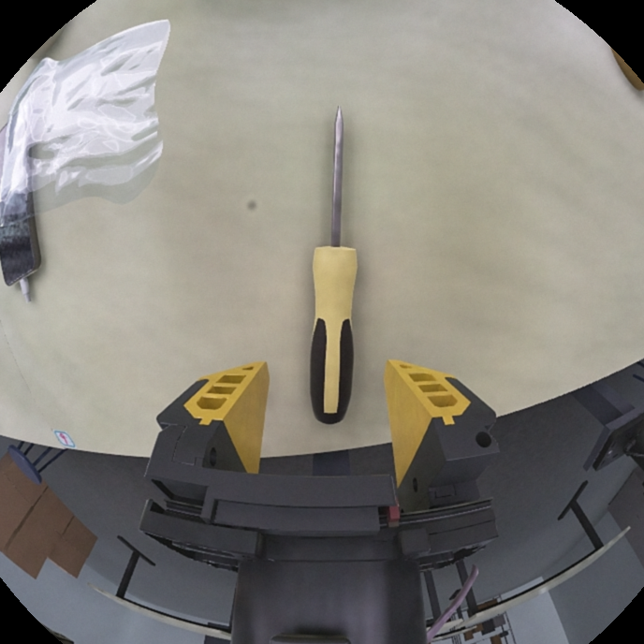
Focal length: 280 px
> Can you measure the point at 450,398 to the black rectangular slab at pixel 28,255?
31.4cm
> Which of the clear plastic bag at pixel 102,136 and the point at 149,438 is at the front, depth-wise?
the clear plastic bag at pixel 102,136
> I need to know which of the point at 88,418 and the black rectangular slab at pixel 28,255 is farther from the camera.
the point at 88,418
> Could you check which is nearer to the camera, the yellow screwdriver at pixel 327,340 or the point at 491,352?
the yellow screwdriver at pixel 327,340
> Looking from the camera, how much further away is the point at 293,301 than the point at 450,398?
6.6cm
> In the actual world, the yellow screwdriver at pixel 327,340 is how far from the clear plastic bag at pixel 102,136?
20.3cm
